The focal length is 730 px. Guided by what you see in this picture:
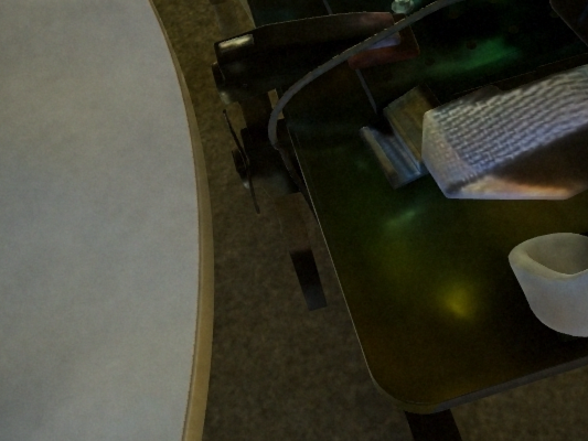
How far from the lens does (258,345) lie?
118.0 centimetres

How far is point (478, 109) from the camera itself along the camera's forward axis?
29.8cm

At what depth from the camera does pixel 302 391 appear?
1.131m

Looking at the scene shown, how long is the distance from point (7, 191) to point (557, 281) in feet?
1.234

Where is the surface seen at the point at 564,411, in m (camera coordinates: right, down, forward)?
(0.388, 0.275, 1.059)

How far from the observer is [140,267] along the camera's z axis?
452 millimetres

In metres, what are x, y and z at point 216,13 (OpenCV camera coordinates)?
(-0.070, -0.187, 0.659)

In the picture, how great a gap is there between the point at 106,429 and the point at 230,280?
2.770 ft

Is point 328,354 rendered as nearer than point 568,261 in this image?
No

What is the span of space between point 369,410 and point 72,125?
73.4 centimetres

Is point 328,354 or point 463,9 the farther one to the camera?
point 328,354

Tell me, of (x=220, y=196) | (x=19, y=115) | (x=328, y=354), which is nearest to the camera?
(x=19, y=115)

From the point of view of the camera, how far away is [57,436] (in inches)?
15.95

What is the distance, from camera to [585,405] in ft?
3.476

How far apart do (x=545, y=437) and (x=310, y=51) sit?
0.832 metres

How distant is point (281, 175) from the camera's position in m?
0.498

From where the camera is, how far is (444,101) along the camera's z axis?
418mm

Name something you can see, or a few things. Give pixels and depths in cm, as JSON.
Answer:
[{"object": "grey cable", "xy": [286, 95], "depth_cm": 40.3}]
